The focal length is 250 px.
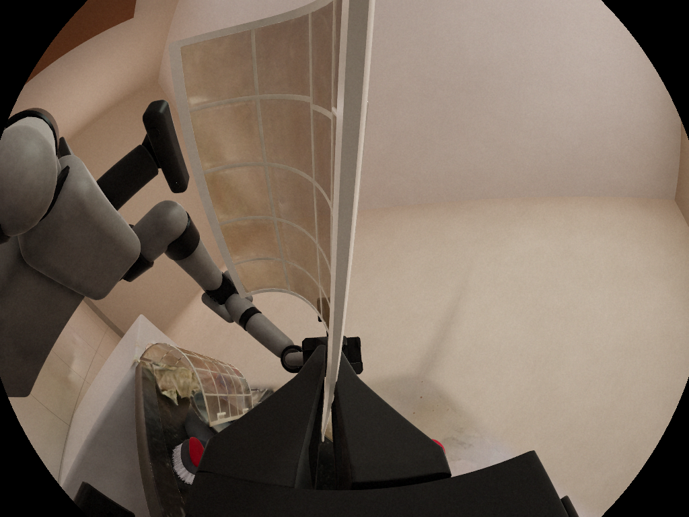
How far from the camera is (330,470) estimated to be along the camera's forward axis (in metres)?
0.633

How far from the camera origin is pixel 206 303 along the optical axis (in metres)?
0.574

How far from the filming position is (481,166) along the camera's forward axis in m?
1.191

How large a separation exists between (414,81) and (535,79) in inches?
24.41

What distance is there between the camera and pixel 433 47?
2.770 feet

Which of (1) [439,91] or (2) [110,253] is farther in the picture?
(1) [439,91]

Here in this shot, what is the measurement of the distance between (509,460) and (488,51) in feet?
4.358

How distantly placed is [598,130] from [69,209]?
63.69 inches

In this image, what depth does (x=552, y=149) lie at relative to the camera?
2.783 ft

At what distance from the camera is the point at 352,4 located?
0.042 ft

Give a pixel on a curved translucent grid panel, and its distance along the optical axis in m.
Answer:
(220, 388), 0.566 m

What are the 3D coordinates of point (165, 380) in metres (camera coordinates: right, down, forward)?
(-0.541, 0.368, 0.563)

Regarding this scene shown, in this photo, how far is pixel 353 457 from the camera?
3.6cm

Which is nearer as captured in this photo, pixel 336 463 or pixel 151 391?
pixel 336 463

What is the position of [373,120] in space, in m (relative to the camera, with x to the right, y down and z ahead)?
(0.180, -0.845, 1.376)

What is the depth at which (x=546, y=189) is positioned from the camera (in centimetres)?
101.5

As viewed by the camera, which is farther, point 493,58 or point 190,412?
point 493,58

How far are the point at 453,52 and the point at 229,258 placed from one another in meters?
1.265
